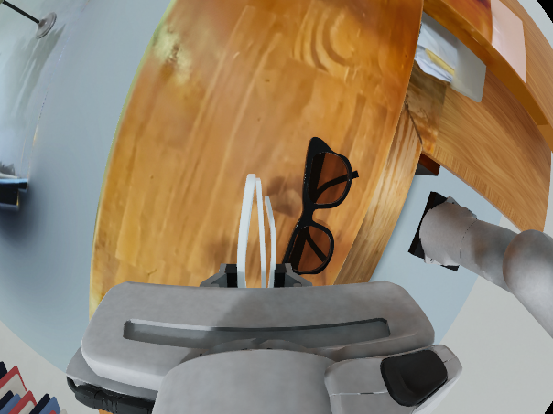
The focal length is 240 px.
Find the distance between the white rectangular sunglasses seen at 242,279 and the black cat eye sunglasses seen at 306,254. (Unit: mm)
108mm
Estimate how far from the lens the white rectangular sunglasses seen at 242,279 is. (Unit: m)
0.183m
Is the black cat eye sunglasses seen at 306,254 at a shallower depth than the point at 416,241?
yes
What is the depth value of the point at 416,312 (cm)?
11.4cm
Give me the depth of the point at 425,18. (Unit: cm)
45.3cm
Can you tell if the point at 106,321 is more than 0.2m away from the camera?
no
